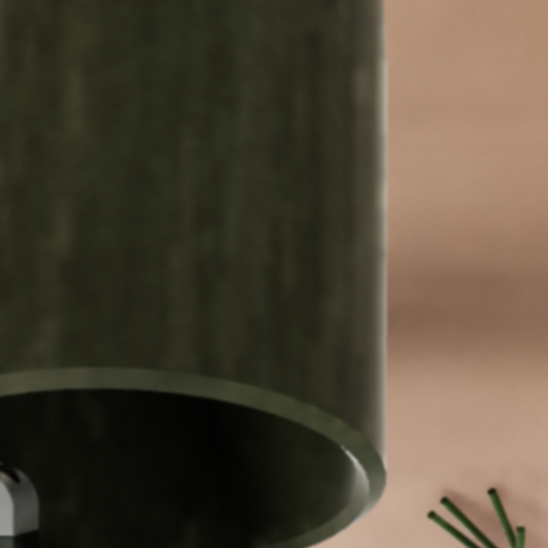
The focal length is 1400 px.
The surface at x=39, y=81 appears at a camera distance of 24 cm.
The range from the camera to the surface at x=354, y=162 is 25 cm.
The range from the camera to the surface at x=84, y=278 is 22 cm.
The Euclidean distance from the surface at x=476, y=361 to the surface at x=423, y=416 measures 8 cm.
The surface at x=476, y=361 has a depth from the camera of 81 cm.
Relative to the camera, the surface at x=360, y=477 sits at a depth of 25 cm.
